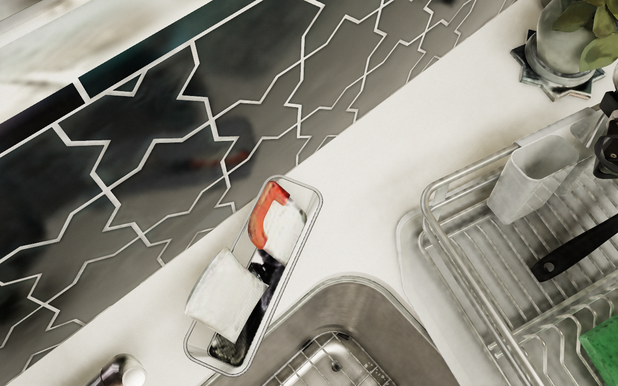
Operator: Which is nearer to us in this shot, the wire grid near (346, 337) or the serving spoon near (570, 256)?
Robot: I'd say the serving spoon.
Operator: Please report the distance between the lens and the point at (89, 294).
Robot: Roughly 0.511 metres.
Operator: Give the depth of the star-shaped trivet near (552, 89) relative to the camera.
Robot: The depth is 0.725 metres.
